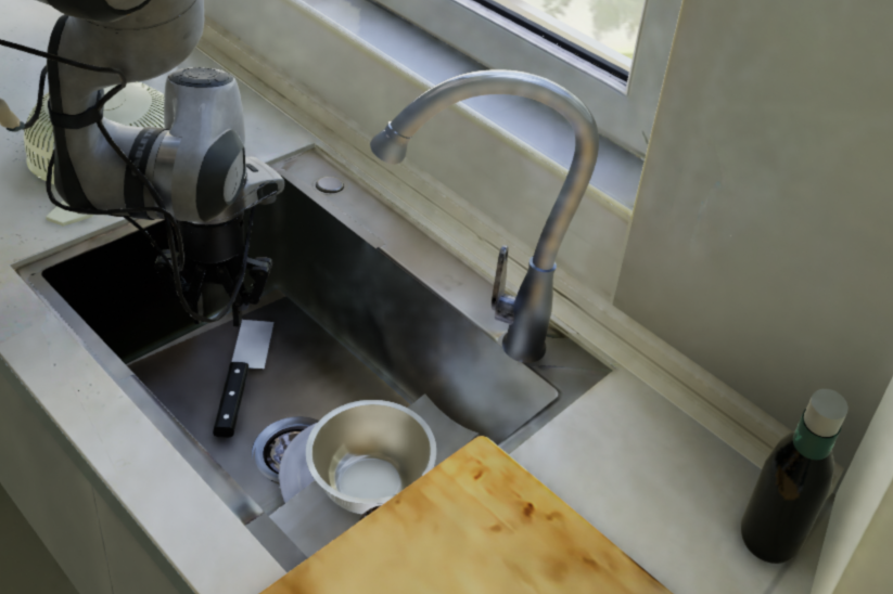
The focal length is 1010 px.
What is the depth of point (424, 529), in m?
0.977
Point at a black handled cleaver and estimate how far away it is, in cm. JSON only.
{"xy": [253, 335], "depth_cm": 146.7}
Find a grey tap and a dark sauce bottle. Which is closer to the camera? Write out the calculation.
Grey tap: at (527, 333), depth ≈ 118.9 cm
Dark sauce bottle: at (795, 493), depth ≈ 95.3 cm
Depths: 95.3 < 118.9
Closer: dark sauce bottle
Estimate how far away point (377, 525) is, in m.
0.974
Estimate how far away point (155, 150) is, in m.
1.043
